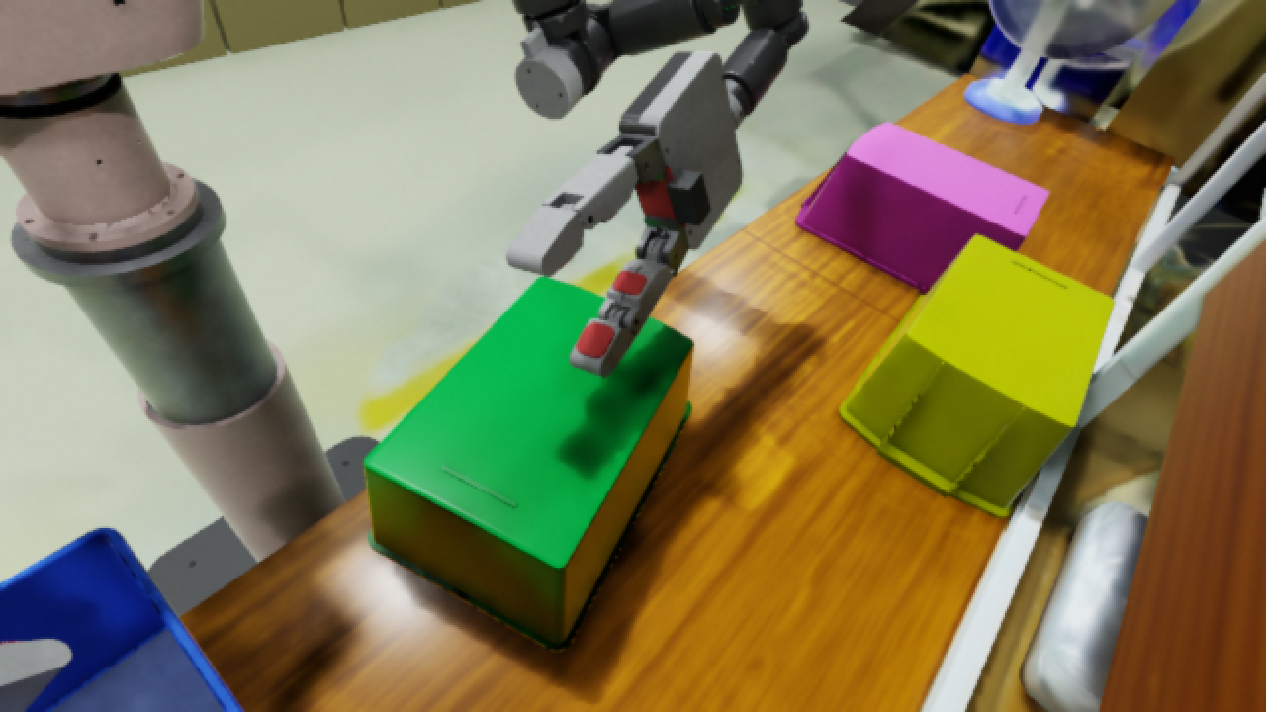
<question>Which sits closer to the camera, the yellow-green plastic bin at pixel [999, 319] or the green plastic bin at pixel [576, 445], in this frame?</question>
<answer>green plastic bin</answer>
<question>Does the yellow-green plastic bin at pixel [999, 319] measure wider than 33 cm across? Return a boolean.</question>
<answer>False</answer>
